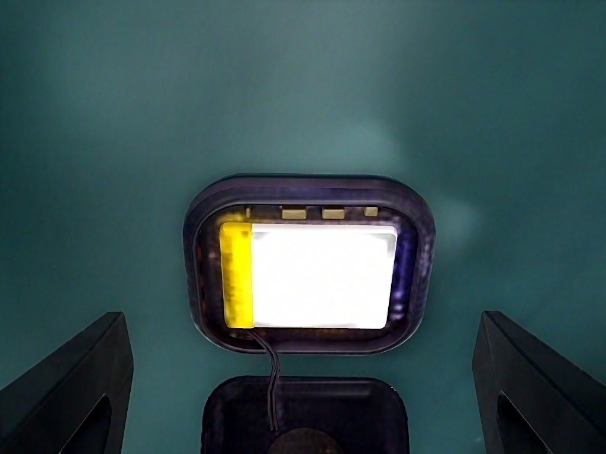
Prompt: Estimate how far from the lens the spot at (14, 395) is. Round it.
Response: 8 cm

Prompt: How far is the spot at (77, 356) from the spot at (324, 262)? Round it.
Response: 5 cm

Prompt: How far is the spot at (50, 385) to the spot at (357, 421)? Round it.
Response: 7 cm

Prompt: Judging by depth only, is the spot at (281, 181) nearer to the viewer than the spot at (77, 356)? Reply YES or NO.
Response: NO

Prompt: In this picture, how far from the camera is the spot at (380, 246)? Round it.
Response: 12 cm

